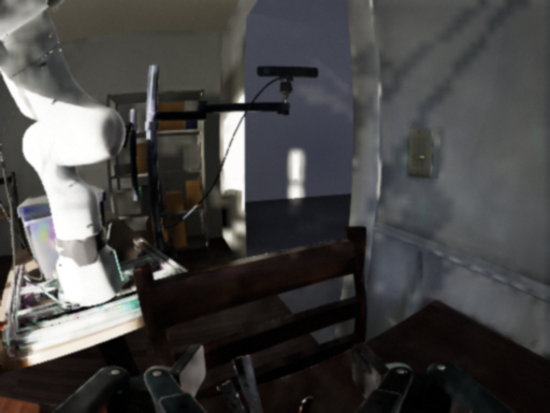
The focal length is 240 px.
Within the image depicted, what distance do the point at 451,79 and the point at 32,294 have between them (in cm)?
115.5

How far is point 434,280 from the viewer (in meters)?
0.513

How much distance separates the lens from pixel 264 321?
1540 mm

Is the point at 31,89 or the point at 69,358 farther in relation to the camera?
the point at 69,358

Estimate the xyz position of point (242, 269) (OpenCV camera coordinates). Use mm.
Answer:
(-53, 101, 381)

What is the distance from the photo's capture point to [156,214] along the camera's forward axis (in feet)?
2.353

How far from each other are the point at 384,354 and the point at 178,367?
1.364ft

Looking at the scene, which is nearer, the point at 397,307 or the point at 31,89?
the point at 31,89

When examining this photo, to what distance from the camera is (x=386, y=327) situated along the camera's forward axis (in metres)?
0.670

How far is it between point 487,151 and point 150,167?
0.889 m

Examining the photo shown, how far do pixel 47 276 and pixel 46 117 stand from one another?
0.488m

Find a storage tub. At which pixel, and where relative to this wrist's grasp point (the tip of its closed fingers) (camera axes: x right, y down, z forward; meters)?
(27, 209), offset (-0.648, -0.083, 0.270)

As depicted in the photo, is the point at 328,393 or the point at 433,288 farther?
the point at 433,288

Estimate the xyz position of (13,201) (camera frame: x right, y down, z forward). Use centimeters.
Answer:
(-107.9, -2.0, 58.7)

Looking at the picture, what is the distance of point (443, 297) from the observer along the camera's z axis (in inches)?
19.08

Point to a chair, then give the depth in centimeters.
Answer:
(298,272), 42.0 centimeters

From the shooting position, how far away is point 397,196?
630mm

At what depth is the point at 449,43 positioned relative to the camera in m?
0.384

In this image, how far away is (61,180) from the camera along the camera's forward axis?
340mm
